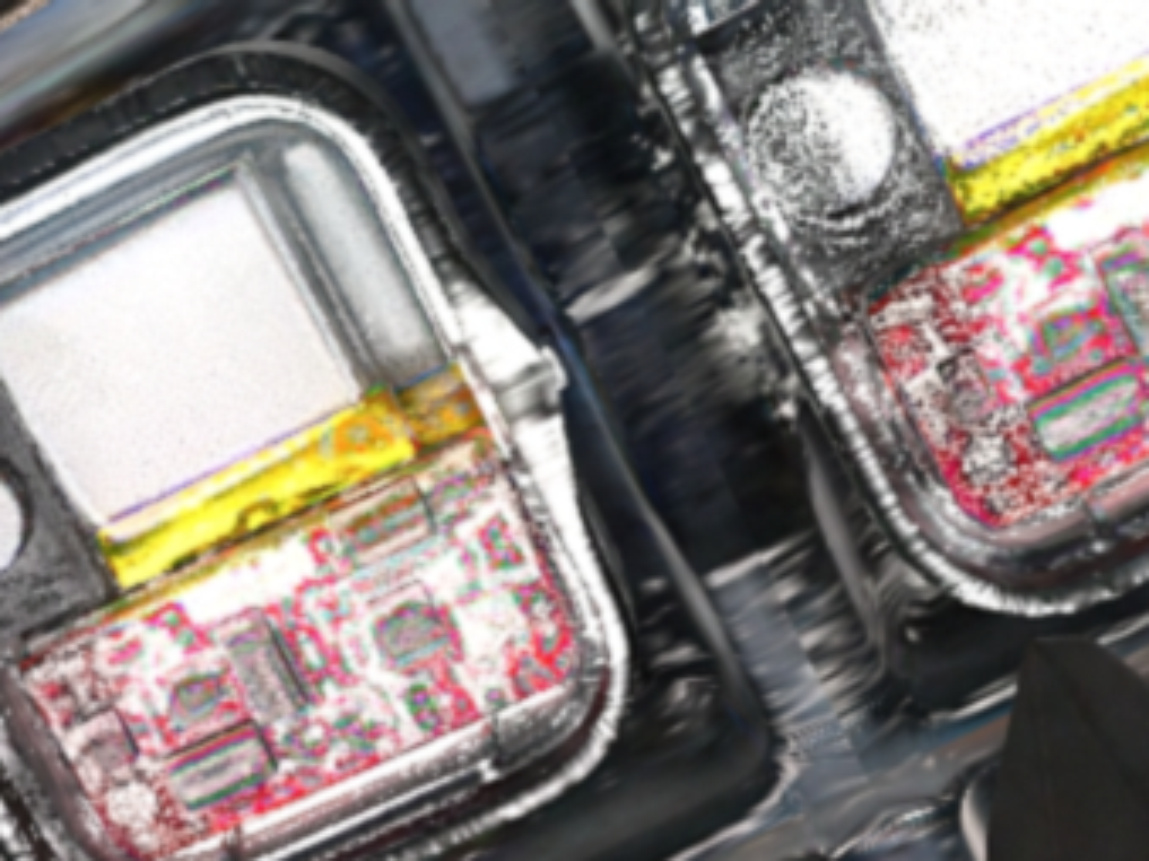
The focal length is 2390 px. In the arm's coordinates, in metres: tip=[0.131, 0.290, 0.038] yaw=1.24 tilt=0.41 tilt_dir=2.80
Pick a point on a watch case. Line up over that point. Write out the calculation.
Watch case: pixel (177, 571)
Spot straight below the gripper: (392, 594)
Offset right in the image ~ -0.012 m
Offset up in the image ~ 0.001 m
Image right, in the arm's axes = (cos(yaw), sin(yaw)) = (cos(1.24), sin(1.24)) = (0.325, 0.946)
Image up, in the arm's axes = (-sin(yaw), cos(yaw)) = (-0.946, 0.325)
Move = offset right * image right + offset up * image up = -0.012 * (0.325, 0.946) + 0.001 * (-0.946, 0.325) = (-0.005, -0.011) m
Target = tip + move = (0.131, 0.290) + (-0.005, -0.011) = (0.126, 0.279) m
Distance to move = sqrt((-0.005)**2 + (-0.011)**2) = 0.012 m
Lined up before the move (within 0.02 m)? 0.012 < 0.02, so yes
